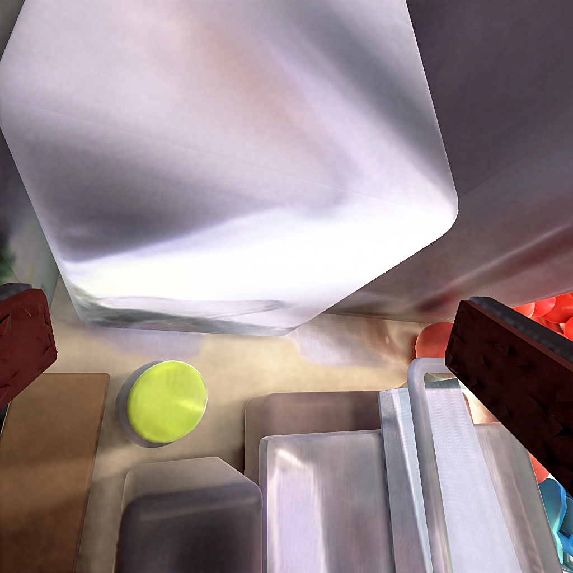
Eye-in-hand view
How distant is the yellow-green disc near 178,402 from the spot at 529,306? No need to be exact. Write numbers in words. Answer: Twenty-four inches.
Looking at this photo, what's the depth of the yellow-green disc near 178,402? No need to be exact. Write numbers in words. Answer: Eight inches.
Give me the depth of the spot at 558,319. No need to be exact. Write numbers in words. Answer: Twenty-seven inches.
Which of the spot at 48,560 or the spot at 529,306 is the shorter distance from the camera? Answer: The spot at 48,560.
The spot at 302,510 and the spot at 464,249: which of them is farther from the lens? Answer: The spot at 464,249.
